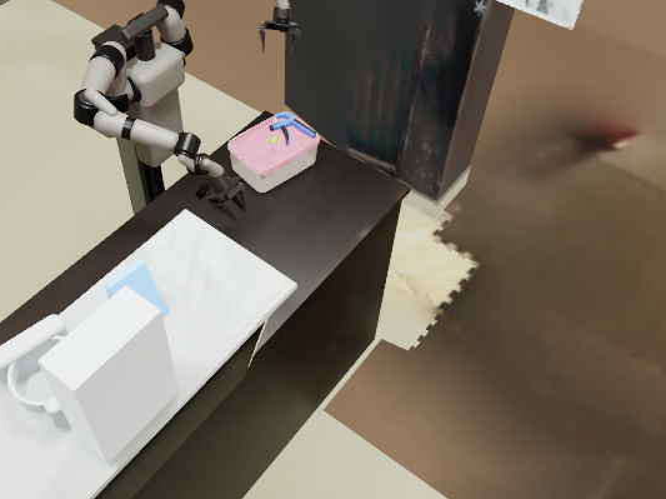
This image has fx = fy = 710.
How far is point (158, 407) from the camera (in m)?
1.443
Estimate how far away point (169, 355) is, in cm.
137.0
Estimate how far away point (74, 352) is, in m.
1.202
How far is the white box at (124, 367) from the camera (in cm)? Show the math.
Actual size ≈ 24.3 cm
Opposite edges: (66, 417), (166, 332)
Size in pixels = sqrt((166 - 66)^2 + (417 - 332)^2) = 131 px
Distance = focal length * actual size / size in pixels = 710 * 24.3 / 131 = 131.7 cm
